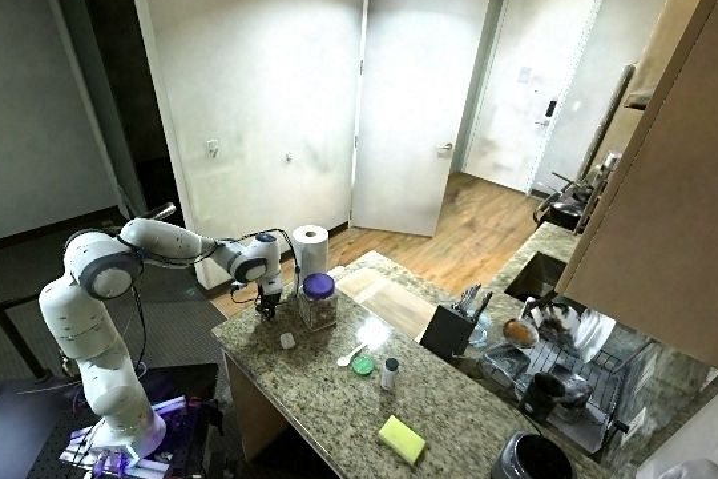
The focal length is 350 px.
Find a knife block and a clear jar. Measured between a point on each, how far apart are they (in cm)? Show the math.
Knife block: pixel (451, 323), depth ≈ 125.5 cm
Clear jar: pixel (317, 319), depth ≈ 125.3 cm
Offset across the image ≈ 48.4 cm
Depth offset = 125.5 - 125.3 = 0.2 cm
Total distance = √(offset across the image² + depth offset²) = √(48.4² + 0.2²) = 48.4 cm
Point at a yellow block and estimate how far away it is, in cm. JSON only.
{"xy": [404, 439], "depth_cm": 95.4}
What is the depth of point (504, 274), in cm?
181.3
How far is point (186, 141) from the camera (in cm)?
211.0
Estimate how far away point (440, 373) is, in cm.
116.3
